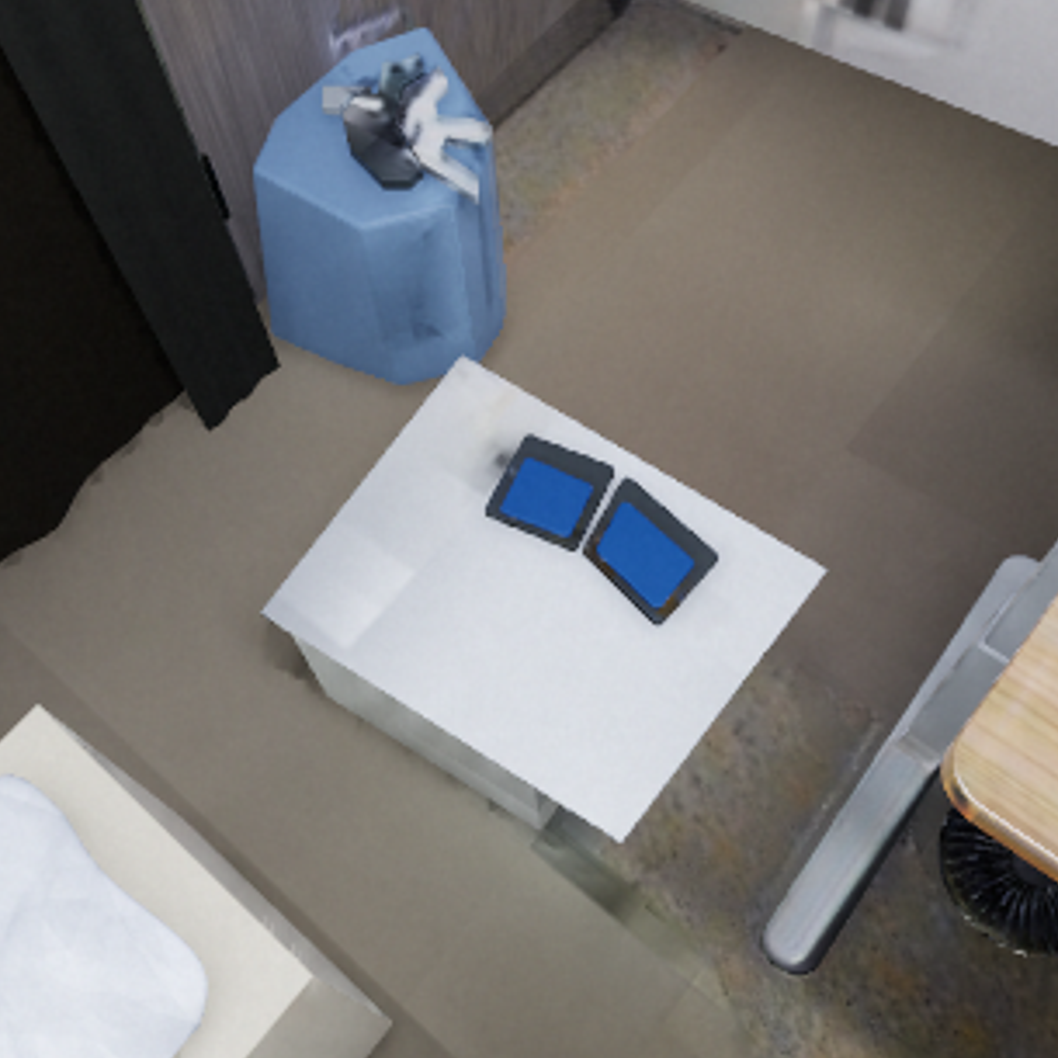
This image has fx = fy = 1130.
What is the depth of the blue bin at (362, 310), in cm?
170.2
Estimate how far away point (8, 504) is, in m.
1.70
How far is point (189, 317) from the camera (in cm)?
169.7
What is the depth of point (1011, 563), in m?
1.57
